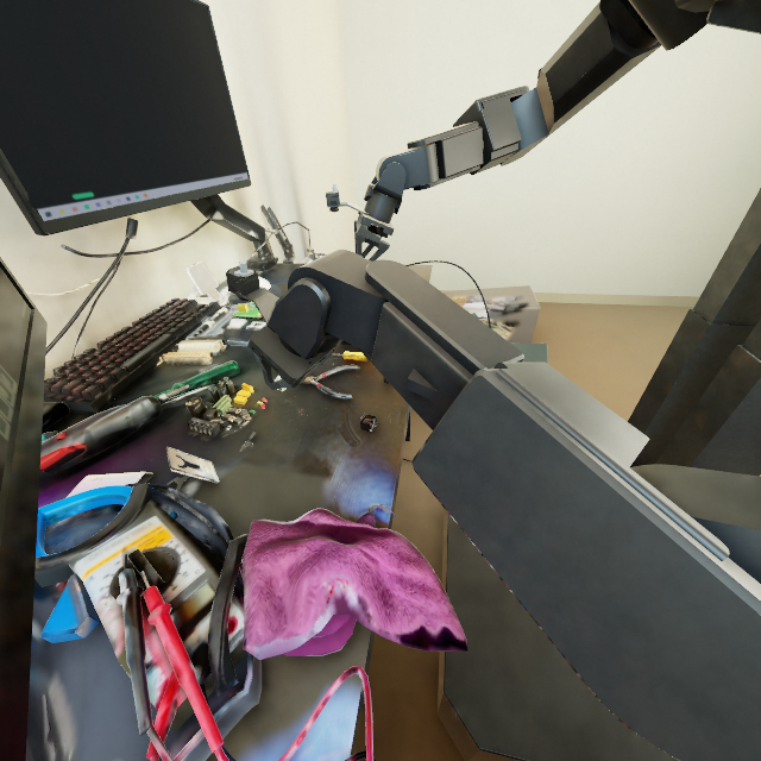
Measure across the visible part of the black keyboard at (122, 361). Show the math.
Real size ~ 34.7 cm
Endpoints: (56, 401), (218, 304)
Size in pixels = sqrt((218 - 56)**2 + (401 - 304)**2) = 189 px
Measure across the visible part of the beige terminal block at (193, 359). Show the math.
Real size ~ 8.7 cm
Endpoints: (164, 359), (213, 359)
Size in pixels = 213 - 164 = 49 px
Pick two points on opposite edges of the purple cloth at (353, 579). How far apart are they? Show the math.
Real size ~ 15.2 cm
Endpoints: (243, 584), (437, 576)
Size in pixels = sqrt((437 - 243)**2 + (584 - 576)**2) = 194 px
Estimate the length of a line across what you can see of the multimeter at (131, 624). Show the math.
Real size ~ 11.2 cm
Endpoints: (42, 630), (209, 620)
Size in pixels = sqrt((209 - 42)**2 + (630 - 620)**2) = 167 px
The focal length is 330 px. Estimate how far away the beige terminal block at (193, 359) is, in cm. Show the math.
Distance = focal length * real size / size in pixels = 330 * 8.7 / 49 = 58.6 cm
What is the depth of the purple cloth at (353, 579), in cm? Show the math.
Distance = focal length * real size / size in pixels = 330 * 15.2 / 194 = 25.9 cm
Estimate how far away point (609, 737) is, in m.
0.56
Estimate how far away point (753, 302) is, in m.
0.38
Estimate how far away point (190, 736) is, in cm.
20.6
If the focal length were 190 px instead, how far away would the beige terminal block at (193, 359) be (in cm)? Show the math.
Distance = focal length * real size / size in pixels = 190 * 8.7 / 49 = 33.7 cm
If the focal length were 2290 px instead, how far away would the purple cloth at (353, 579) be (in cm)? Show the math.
Distance = focal length * real size / size in pixels = 2290 * 15.2 / 194 = 179.4 cm
